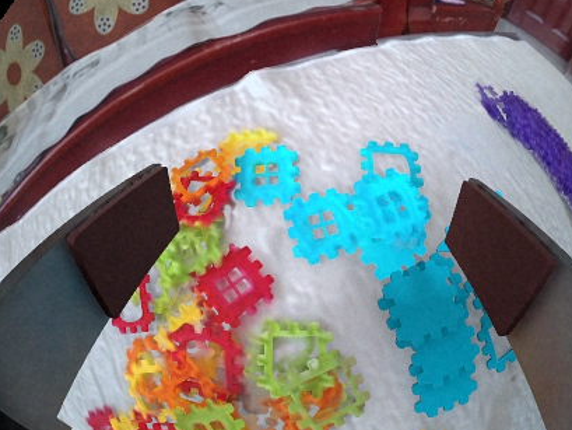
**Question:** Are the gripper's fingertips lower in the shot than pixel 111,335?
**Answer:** no

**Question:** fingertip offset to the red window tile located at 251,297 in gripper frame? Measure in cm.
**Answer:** left by 4.6 cm / down by 10.2 cm / forward by 5.5 cm

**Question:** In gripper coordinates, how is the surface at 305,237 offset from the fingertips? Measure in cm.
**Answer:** left by 0.8 cm / down by 7.2 cm / forward by 9.0 cm

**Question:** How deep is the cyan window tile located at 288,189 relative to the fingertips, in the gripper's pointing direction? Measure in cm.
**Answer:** roughly 12.3 cm

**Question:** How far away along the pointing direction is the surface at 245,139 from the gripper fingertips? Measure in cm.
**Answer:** roughly 16.6 cm

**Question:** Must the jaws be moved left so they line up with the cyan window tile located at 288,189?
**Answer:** yes

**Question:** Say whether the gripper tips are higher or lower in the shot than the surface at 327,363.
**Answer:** higher

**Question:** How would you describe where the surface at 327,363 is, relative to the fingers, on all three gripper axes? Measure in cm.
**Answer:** right by 0.9 cm / down by 12.0 cm / forward by 1.5 cm

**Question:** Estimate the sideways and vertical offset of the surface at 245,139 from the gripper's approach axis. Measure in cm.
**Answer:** left by 6.7 cm / down by 1.4 cm

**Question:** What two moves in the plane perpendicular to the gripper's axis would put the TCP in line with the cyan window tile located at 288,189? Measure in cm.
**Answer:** left by 2.2 cm / down by 4.8 cm

